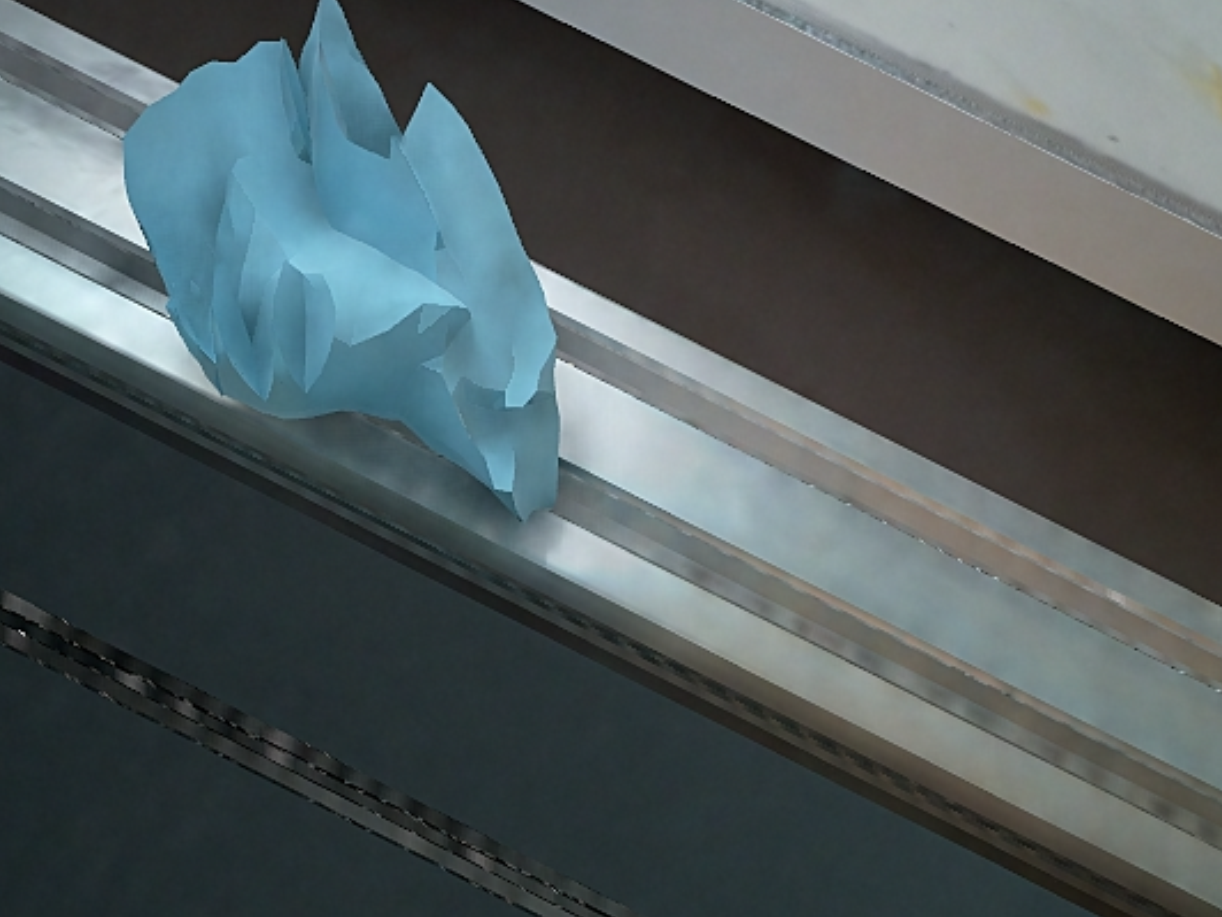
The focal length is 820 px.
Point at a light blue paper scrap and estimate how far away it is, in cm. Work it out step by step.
Location: (364, 258)
Opposite edges: (209, 62), (510, 510)
Apparent size = √((510 - 209)² + (510 - 62)²) = 540 px
True size ≈ 8.5 cm
Distance from the camera = focal length × true size / apparent size = 820 × 8.5 / 540 = 12.9 cm
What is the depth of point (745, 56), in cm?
15.0
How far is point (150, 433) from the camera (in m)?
0.157
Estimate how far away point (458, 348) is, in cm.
12.1
